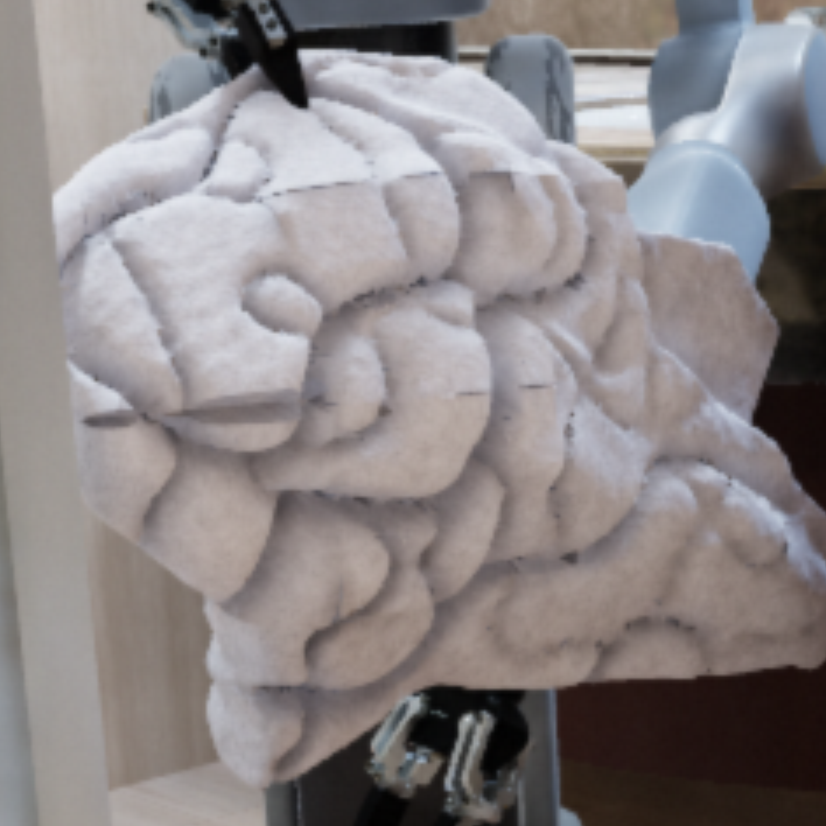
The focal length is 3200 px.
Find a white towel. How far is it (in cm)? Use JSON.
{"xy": [320, 463], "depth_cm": 143.4}
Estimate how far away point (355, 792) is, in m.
2.237
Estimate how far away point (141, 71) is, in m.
3.542
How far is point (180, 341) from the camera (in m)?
1.390
